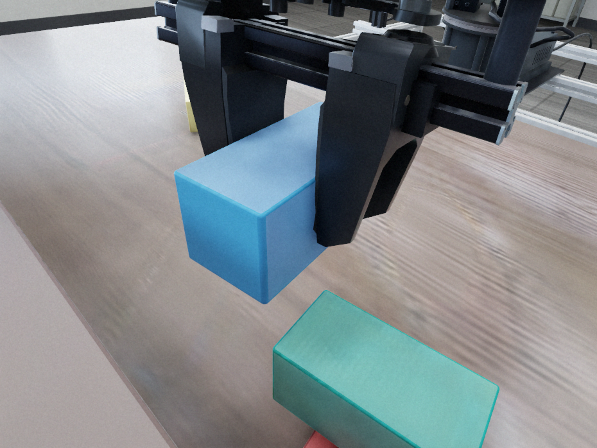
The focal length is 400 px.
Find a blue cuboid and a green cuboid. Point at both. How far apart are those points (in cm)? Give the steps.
Blue cuboid: pixel (269, 167), depth ≈ 9.8 cm
Green cuboid: pixel (357, 393), depth ≈ 11.0 cm
Difference across the image ≈ 6.5 cm
Depth difference = 11.0 - 9.8 = 1.2 cm
Straight-line distance = √(difference across the image² + depth difference²) = √(6.5² + 1.2²) = 6.6 cm
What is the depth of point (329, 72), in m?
0.081
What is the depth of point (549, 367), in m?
0.187
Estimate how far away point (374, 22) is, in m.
0.722
